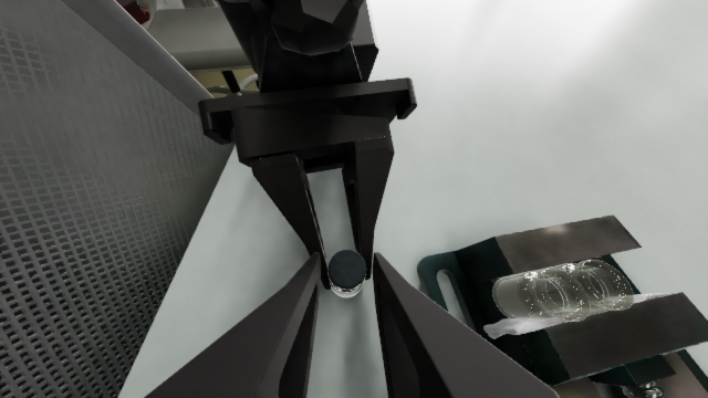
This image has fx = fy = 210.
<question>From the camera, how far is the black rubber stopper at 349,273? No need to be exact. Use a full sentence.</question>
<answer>Along the camera's viewing axis, the black rubber stopper at 349,273 is 10 centimeters out.</answer>
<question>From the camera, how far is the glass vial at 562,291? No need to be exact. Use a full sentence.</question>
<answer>Along the camera's viewing axis, the glass vial at 562,291 is 9 centimeters out.</answer>
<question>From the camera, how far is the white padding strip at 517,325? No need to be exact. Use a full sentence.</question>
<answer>Along the camera's viewing axis, the white padding strip at 517,325 is 9 centimeters out.</answer>
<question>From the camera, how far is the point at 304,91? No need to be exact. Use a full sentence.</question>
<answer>Along the camera's viewing axis, the point at 304,91 is 9 centimeters out.</answer>
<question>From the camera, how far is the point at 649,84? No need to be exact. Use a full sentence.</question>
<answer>Along the camera's viewing axis, the point at 649,84 is 27 centimeters out.</answer>
